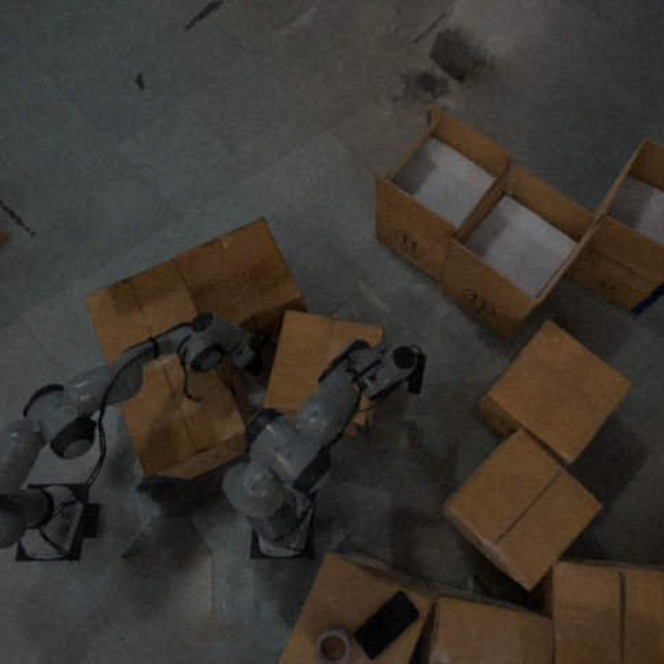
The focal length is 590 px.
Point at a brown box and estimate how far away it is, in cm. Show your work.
Pixel: (343, 580)
Edges: (305, 602), (414, 646)
Apparent size = √((414 - 305)² + (646 - 602)²) = 118 px
True size ≈ 33.0 cm
Depth = focal length · true size / apparent size = 590 · 33.0 / 118 = 165.0 cm
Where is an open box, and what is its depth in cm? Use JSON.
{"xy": [614, 274], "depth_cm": 210.6}
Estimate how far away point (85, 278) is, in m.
2.341
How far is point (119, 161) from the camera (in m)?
2.497
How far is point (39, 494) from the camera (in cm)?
174.9
